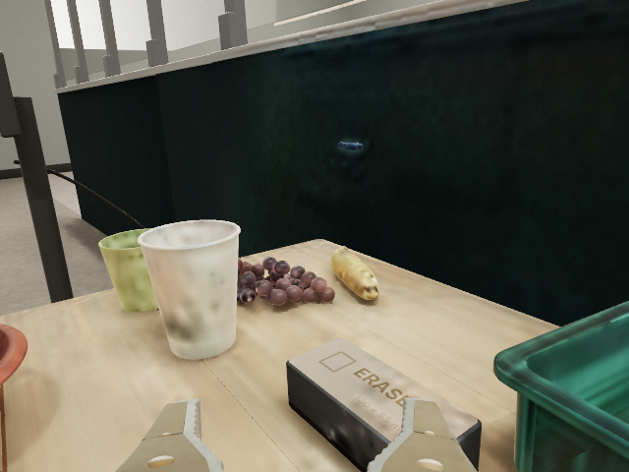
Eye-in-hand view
For the white cup at <194, 304> and the dark red grapes at <248, 278>, which is farther from the camera?

The dark red grapes

I want to know how far the spot at pixel <45, 349> is from the camera.

Roughly 0.425 m

distance camera the spot at pixel <482, 318>

Roughly 0.451 m

